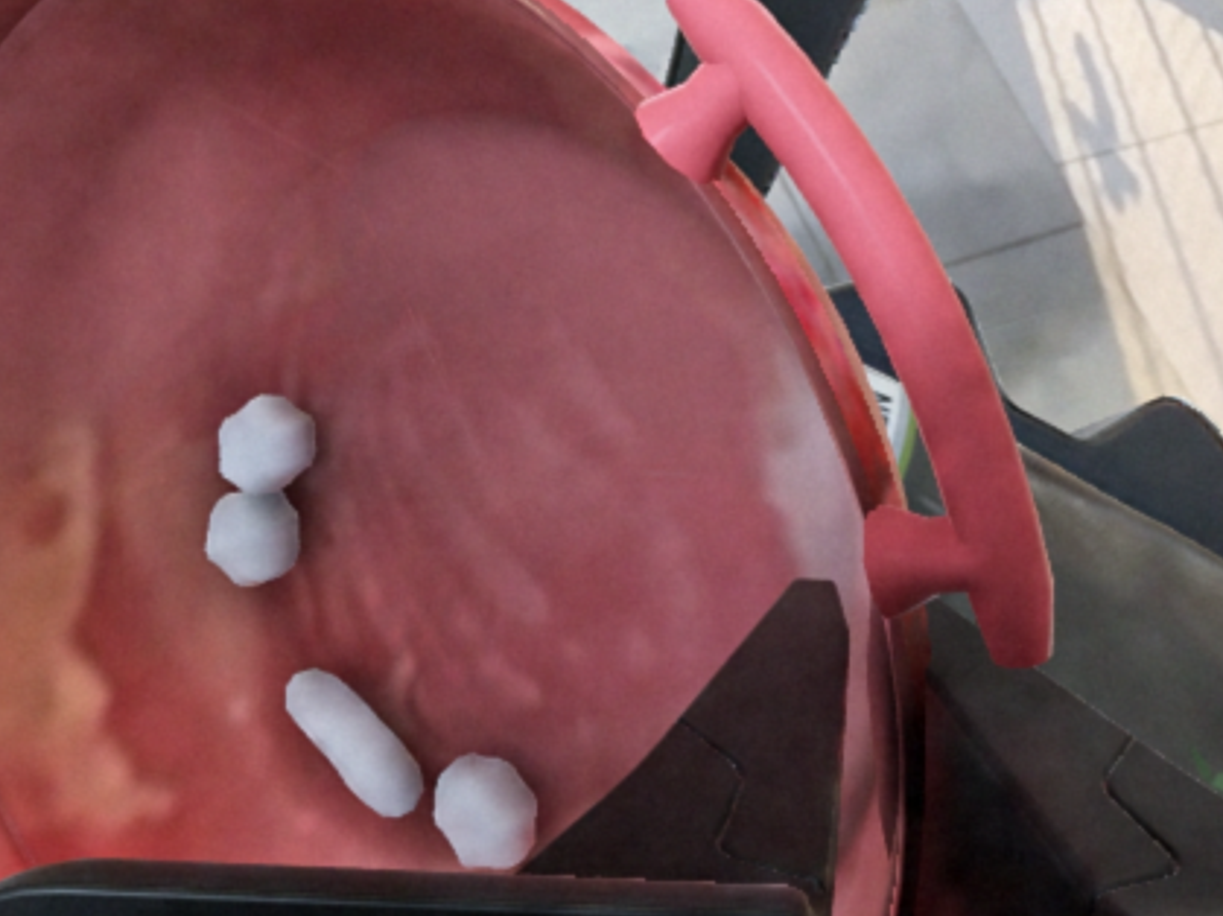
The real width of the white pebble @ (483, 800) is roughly 13 mm.
